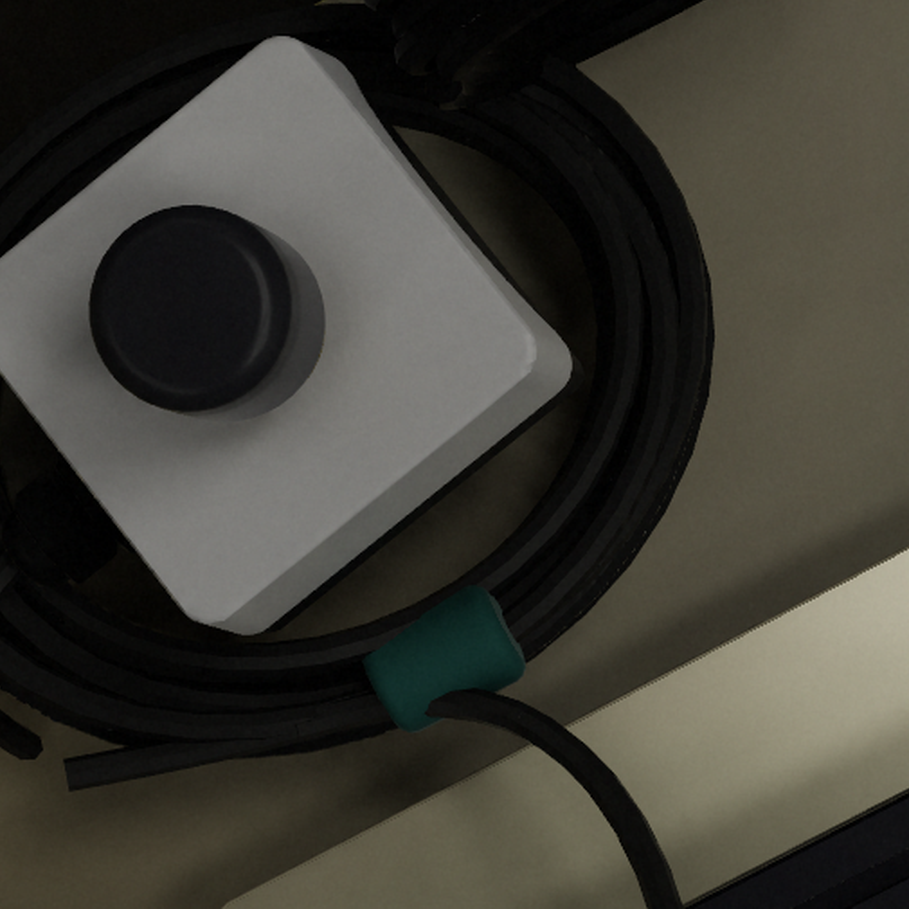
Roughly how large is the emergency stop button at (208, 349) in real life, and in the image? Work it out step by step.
Physical span ~ 8.2 cm
Edge pixels: (81, 192), (373, 554)
Apparent span = sqrt((373 - 81)**2 + (554 - 192)**2) = 465 px
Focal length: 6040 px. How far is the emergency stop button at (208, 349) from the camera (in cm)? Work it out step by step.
Depth = focal length * physical span / apparent span = 6040 * 8.2 / 465 = 106.5 cm
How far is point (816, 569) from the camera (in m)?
1.12
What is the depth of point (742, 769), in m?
1.10
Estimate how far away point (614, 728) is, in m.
1.11
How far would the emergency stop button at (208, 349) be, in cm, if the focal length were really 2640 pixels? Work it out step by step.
Depth = focal length * physical span / apparent span = 2640 * 8.2 / 465 = 46.6 cm
